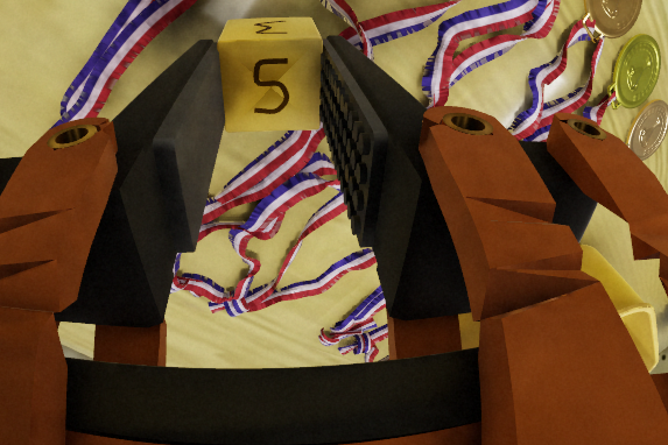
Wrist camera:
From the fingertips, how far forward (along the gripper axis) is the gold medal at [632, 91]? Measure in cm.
2.1 cm along the approach axis.
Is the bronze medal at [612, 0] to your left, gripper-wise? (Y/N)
N
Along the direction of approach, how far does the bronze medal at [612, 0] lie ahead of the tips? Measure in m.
The bronze medal at [612, 0]: 0.019 m.
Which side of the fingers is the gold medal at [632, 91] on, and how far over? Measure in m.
Estimate: 0.168 m to the right.
